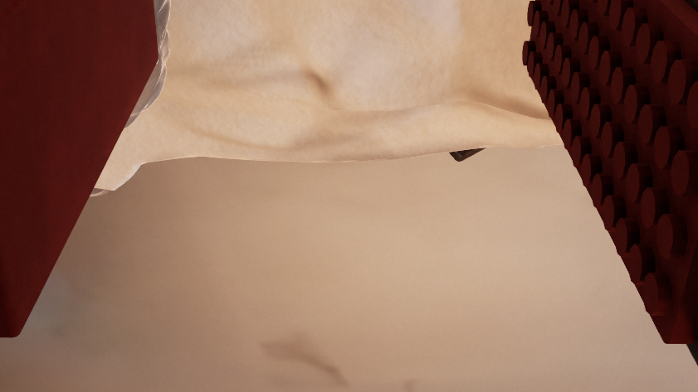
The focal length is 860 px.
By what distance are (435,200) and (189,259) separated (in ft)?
1.357

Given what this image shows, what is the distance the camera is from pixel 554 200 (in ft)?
4.341

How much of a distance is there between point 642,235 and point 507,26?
0.228 meters

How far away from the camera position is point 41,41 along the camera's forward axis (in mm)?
66

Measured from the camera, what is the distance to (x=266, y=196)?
4.343 feet

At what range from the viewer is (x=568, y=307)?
1481 mm

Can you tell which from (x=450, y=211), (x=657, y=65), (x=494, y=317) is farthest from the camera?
(x=494, y=317)

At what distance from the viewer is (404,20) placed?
0.957ft

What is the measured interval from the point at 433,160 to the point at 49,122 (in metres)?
1.217

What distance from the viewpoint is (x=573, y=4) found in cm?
8.7

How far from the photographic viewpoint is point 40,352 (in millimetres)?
1569

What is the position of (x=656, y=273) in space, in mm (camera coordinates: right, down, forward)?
(23, 6, 64)

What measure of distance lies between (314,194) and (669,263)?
1.259m

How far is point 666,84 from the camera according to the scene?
6.4 cm

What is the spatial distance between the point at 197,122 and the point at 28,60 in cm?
27.6

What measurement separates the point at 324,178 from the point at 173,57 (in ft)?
3.253

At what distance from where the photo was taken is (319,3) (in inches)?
11.35

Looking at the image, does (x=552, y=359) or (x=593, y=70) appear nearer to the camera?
(x=593, y=70)

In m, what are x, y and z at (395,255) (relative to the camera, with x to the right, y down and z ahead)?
(0.076, 0.097, 1.403)

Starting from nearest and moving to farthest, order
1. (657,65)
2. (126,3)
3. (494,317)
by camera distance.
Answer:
(657,65)
(126,3)
(494,317)

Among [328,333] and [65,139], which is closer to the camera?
[65,139]

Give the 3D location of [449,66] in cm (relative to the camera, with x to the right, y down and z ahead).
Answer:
(3.6, -4.6, 30.8)

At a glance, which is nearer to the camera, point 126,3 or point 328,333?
point 126,3
